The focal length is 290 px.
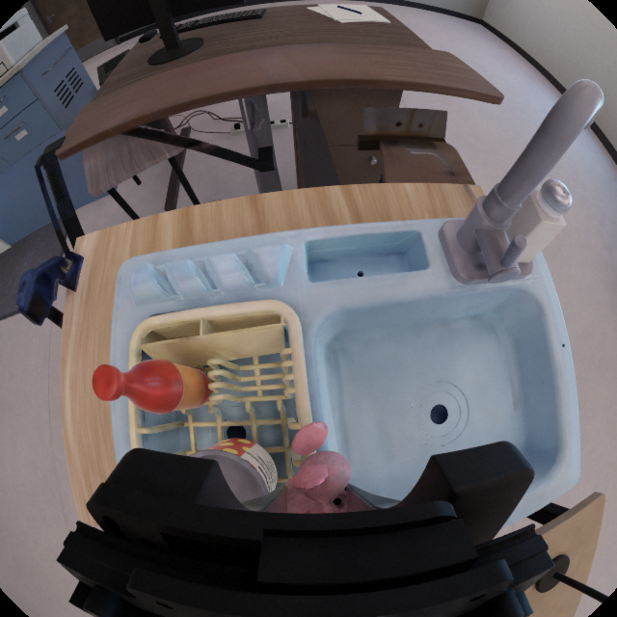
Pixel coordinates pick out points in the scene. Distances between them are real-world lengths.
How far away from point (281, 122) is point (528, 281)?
1459 mm

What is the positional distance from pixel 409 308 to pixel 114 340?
9.22 inches

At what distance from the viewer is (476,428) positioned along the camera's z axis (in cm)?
21.8

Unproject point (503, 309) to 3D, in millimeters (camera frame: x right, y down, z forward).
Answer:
(190, 1, 234)

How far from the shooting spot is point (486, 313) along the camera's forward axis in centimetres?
24.5

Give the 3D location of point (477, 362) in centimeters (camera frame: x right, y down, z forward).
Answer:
(16.0, 5.1, 23.6)

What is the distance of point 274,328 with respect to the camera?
7.45 inches

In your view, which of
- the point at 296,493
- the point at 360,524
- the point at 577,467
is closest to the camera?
the point at 360,524

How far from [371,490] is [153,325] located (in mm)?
220

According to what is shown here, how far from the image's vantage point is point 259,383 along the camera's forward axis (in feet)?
0.698

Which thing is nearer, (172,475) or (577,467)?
(172,475)

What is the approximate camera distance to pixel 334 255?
0.791 ft

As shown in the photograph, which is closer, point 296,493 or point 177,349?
point 296,493

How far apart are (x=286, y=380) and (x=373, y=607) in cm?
16.1

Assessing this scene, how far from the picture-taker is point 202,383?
0.193m

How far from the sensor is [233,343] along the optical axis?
0.653 feet

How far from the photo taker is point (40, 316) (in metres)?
0.247

